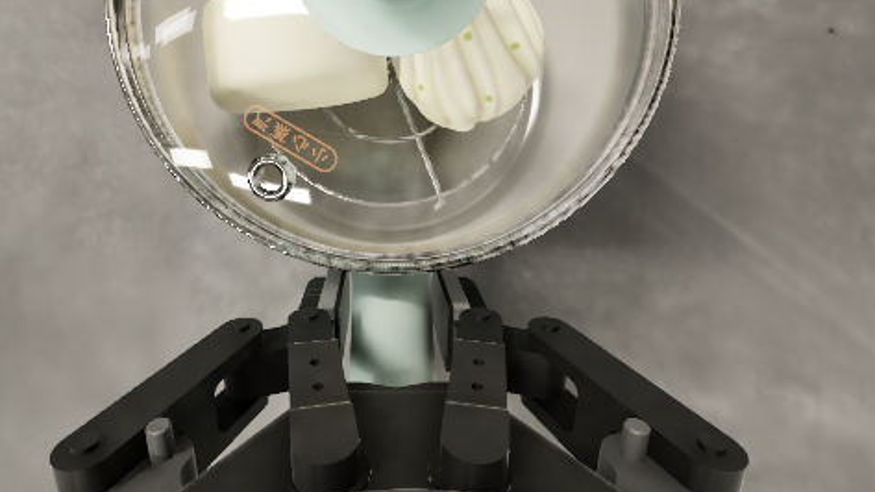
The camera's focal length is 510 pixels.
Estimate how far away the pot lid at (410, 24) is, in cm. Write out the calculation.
True span ≈ 15.4 cm
Edge pixels: (105, 24), (678, 24)
Apparent span = 678 - 105 = 573 px
Depth = focal length × true span / apparent span = 510 × 15.4 / 573 = 13.7 cm
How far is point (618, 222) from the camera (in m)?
0.231
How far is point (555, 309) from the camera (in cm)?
22.9
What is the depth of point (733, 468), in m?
0.093
